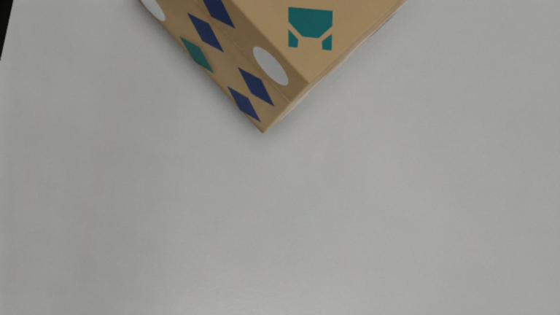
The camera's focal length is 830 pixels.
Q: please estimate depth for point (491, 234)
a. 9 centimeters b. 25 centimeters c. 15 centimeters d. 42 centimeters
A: b. 25 centimeters
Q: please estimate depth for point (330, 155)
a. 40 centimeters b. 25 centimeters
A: b. 25 centimeters
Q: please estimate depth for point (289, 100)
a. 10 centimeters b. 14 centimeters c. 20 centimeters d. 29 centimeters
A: c. 20 centimeters
